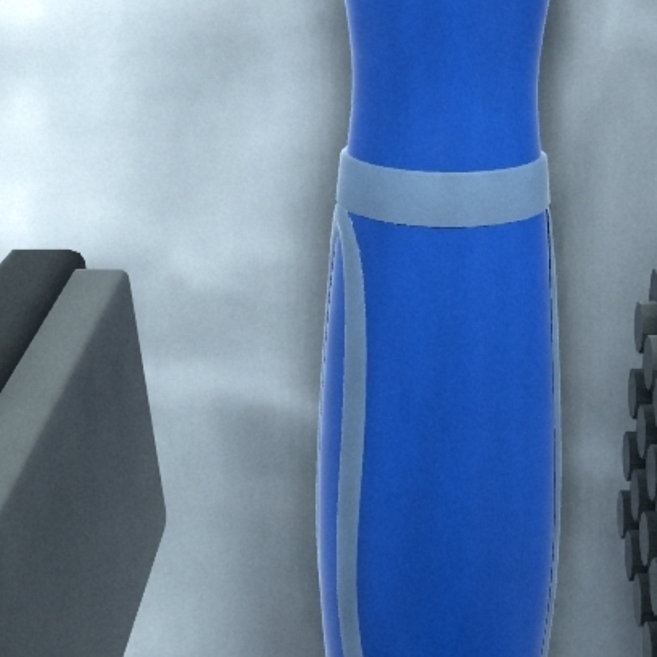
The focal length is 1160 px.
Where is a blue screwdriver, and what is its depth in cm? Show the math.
Location: (448, 324)
Endpoints: (323, 338), (558, 338)
Span in the image = 558 − 323 = 235 px
Actual span ≈ 1.9 cm
Depth = focal length × actual span / span in the image = 1160 × 1.9 / 235 = 9.4 cm
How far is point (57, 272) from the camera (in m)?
0.069
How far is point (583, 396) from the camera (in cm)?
11.0
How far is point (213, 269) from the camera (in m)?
0.109
